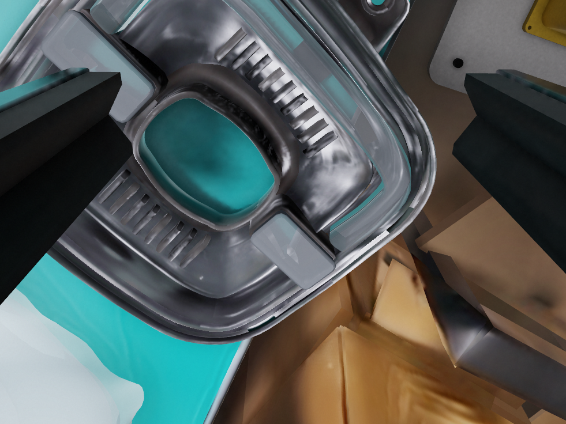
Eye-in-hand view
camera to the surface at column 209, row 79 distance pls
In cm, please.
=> 14.7 cm
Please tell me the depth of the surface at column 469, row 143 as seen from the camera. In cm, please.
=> 11.2 cm
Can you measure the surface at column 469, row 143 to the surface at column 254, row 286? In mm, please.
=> 104 mm
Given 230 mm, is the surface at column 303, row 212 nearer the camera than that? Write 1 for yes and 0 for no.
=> 1
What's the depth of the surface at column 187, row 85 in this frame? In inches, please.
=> 5.7 in
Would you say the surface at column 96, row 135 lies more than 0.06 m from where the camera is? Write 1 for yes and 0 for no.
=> 1
